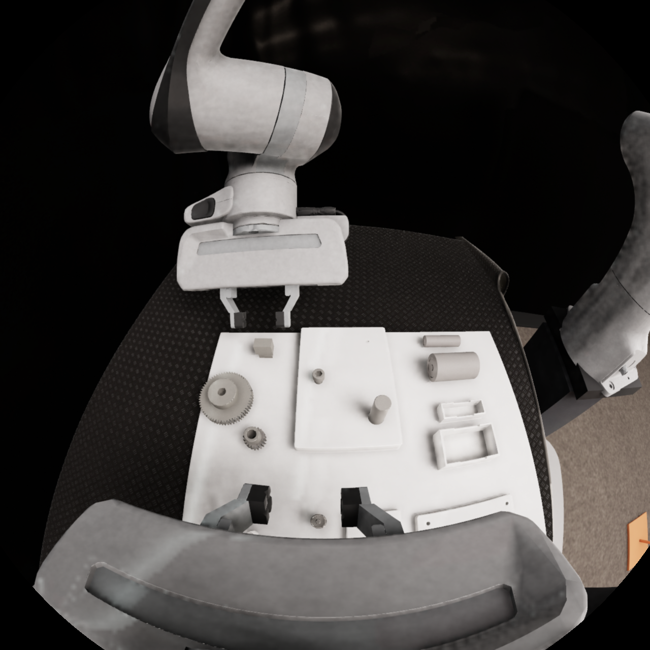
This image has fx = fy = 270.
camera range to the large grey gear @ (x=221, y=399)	263 mm
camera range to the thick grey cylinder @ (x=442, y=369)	277 mm
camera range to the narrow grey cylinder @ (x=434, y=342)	321 mm
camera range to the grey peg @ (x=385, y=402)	232 mm
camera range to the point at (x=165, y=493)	213 mm
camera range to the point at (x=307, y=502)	215 mm
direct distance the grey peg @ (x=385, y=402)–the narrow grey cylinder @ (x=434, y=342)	132 mm
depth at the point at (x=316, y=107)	178 mm
